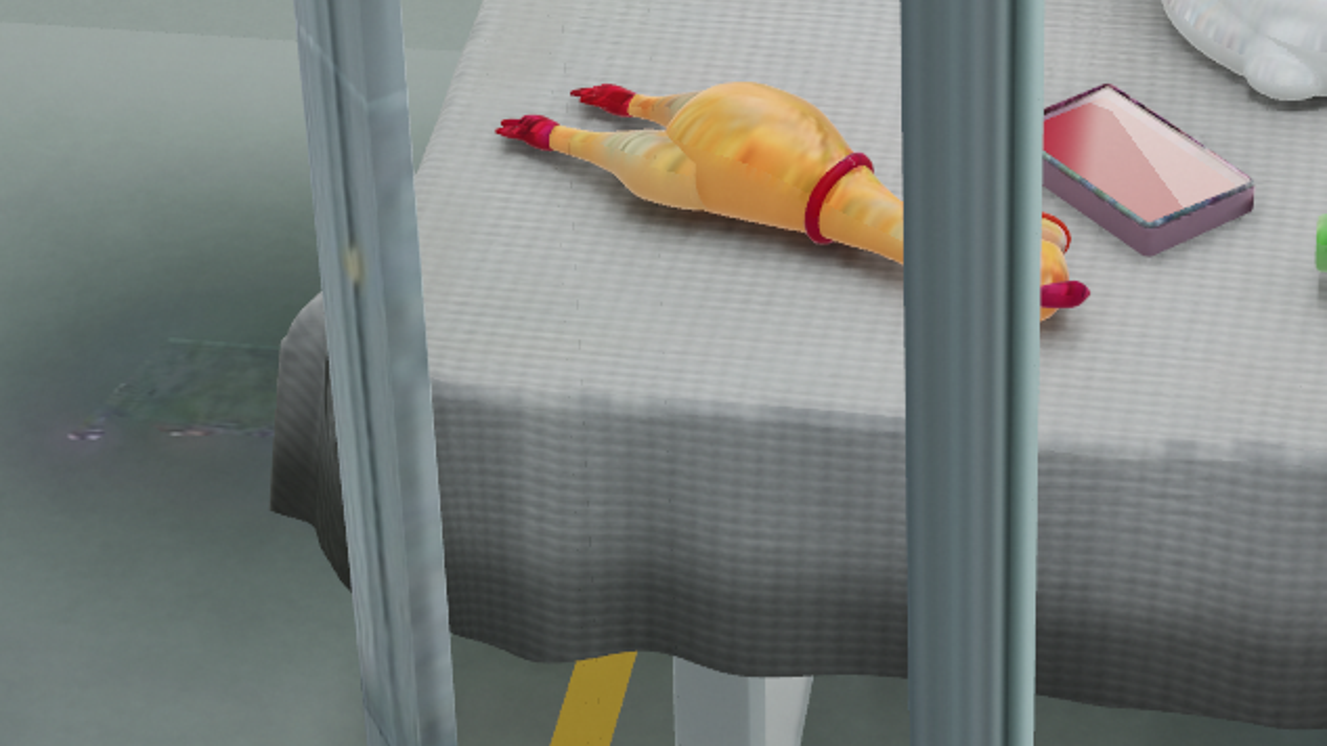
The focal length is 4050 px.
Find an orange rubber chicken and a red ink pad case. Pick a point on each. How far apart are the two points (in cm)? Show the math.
Orange rubber chicken: at (803, 154), depth ≈ 218.8 cm
Red ink pad case: at (1116, 174), depth ≈ 220.7 cm
Gap in the image plane ≈ 17.3 cm
Depth gap = 220.7 − 218.8 = 1.9 cm
Distance = √(gap in the image plane² + depth gap²) = √(17.3² + 1.9²) = 17.4 cm
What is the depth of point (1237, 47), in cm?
229.9
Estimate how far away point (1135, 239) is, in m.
2.177
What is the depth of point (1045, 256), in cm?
211.5
